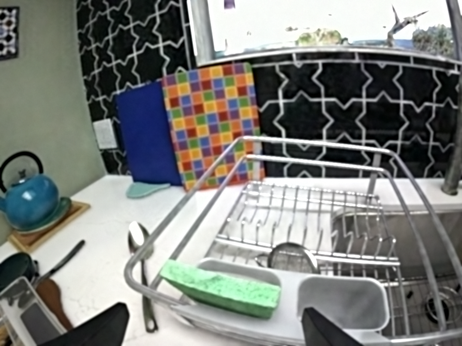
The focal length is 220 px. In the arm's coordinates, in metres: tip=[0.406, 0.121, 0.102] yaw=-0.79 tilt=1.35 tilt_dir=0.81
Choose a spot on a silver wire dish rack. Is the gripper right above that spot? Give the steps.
Silver wire dish rack: at (169, 301)
Spot straight below the gripper: below the picture
Offset right in the picture ~ -0.046 m
Offset up in the picture ~ 0.043 m
Picture right, in the arm's axes = (cos(yaw), sin(yaw)) = (cos(-0.79), sin(-0.79)) = (0.704, -0.710)
Picture up, in the arm's axes = (-sin(yaw), cos(yaw)) = (0.710, 0.704)
Move = offset right * picture right + offset up * picture up = -0.046 * (0.704, -0.710) + 0.043 * (0.710, 0.704) = (-0.002, 0.063) m
Goal = tip + move = (0.406, 0.121) + (-0.002, 0.063) = (0.404, 0.184) m
Distance to move = sqrt((-0.002)**2 + 0.063**2) = 0.063 m
Lined up (within 0.02 m)? 0.063 >= 0.02, so no
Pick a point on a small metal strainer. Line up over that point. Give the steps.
Small metal strainer: at (279, 248)
Spot straight below the gripper: below the picture
Offset right in the picture ~ 0.057 m
Offset up in the picture ~ 0.152 m
Picture right, in the arm's axes = (cos(yaw), sin(yaw)) = (cos(-0.79), sin(-0.79)) = (0.704, -0.710)
Picture up, in the arm's axes = (-sin(yaw), cos(yaw)) = (0.710, 0.704)
Move = offset right * picture right + offset up * picture up = 0.057 * (0.704, -0.710) + 0.152 * (0.710, 0.704) = (0.148, 0.067) m
Goal = tip + move = (0.406, 0.121) + (0.148, 0.067) = (0.554, 0.188) m
Distance to move = sqrt(0.148**2 + 0.067**2) = 0.162 m
Lined up before the move (within 0.02 m)? 0.162 >= 0.02, so no
